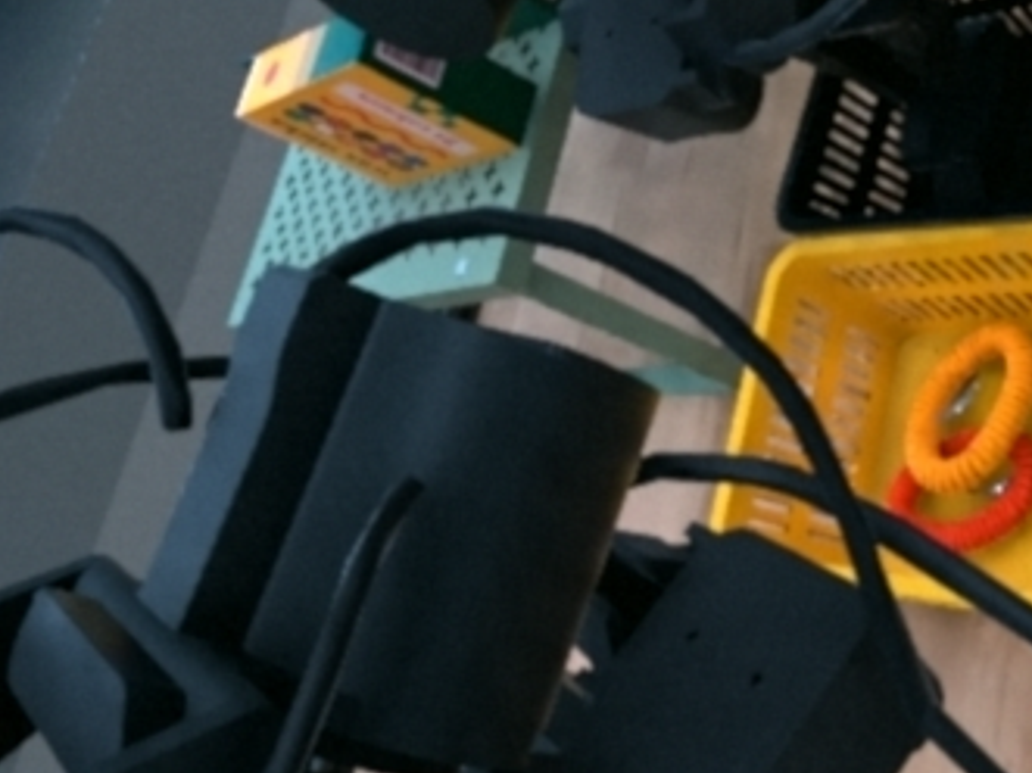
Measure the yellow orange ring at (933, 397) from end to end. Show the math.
Physical size ≈ 6.2 cm
Edges: (931, 488), (1013, 324)
Apparent size = √((1013 - 931)² + (488 - 324)²) = 183 px
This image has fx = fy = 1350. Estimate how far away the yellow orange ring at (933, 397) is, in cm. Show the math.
Distance from the camera = focal length · physical size / apparent size = 1350 · 6.2 / 183 = 45.7 cm
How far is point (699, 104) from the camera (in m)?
0.36
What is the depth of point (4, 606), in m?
0.21
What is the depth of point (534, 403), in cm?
19.7
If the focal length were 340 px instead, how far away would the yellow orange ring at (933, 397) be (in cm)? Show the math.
Distance from the camera = focal length · physical size / apparent size = 340 · 6.2 / 183 = 11.5 cm
